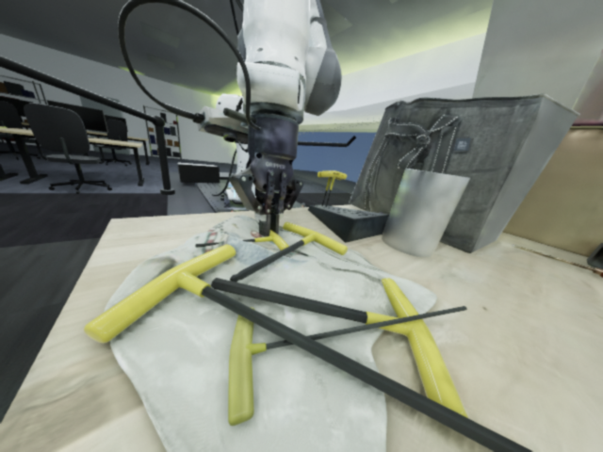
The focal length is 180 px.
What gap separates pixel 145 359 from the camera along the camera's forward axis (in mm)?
120

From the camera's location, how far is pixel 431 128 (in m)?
0.383

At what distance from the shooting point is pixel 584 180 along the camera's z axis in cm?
49.0

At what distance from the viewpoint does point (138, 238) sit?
0.260 metres

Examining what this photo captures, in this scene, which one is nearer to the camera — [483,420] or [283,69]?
[483,420]

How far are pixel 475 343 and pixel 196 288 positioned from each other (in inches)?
10.94

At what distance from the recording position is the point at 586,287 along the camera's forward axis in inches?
12.90

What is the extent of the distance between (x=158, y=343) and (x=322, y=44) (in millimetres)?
482

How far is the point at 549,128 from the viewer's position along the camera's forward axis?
1.176 ft

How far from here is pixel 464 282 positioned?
0.920 ft

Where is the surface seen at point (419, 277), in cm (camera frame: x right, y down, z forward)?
(18.3, 8.0, 27.6)

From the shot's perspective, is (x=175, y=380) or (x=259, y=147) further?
(x=259, y=147)

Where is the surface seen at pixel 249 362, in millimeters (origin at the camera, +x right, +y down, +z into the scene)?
(-36, 94, 124)

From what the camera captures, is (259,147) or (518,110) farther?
(518,110)

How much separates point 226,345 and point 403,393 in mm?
125

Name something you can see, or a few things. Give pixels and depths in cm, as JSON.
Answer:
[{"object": "small yellow hex key", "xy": [279, 239], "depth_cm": 28.2}, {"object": "large yellow hex key", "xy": [175, 278], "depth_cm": 16.9}, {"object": "black wedge holder", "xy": [356, 225], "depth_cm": 35.3}]

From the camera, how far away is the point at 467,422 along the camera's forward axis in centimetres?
10.2

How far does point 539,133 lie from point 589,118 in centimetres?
35.6
